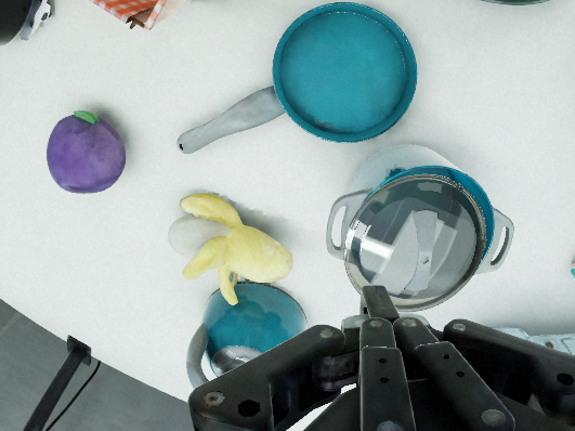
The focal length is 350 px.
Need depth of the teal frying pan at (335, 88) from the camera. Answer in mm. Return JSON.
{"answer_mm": 281}
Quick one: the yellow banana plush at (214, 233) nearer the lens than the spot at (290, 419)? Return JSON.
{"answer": false}
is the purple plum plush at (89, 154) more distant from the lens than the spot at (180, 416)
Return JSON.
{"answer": false}
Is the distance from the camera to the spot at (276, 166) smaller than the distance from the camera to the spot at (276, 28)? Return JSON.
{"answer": false}
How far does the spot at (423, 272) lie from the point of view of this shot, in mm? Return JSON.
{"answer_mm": 234}
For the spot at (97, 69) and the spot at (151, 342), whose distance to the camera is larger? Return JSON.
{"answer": "spot at (151, 342)"}
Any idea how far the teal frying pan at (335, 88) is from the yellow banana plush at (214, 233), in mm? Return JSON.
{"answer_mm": 161}
